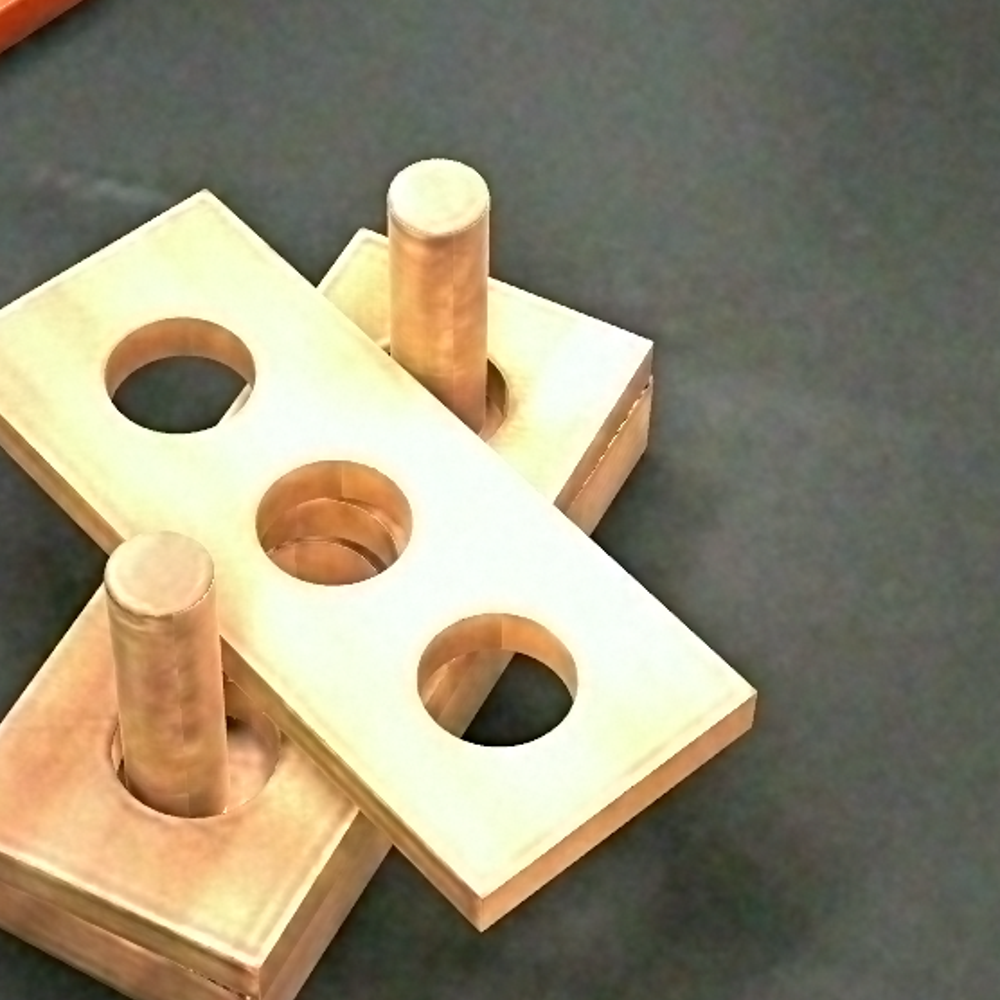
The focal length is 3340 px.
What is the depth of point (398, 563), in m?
0.265
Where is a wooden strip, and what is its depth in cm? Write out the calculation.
Pixel: (35, 822)
Endpoints: (10, 710), (307, 926)
Apparent size = sqrt((307 - 10)^2 + (926 - 710)^2) = 367 px
Actual size: about 3.0 cm
Distance = focal length * actual size / apparent size = 3340 * 3.0 / 367 = 27.3 cm
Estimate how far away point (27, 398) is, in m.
0.274
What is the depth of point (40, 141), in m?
0.320
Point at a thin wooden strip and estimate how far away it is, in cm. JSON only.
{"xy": [637, 743], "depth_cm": 25.6}
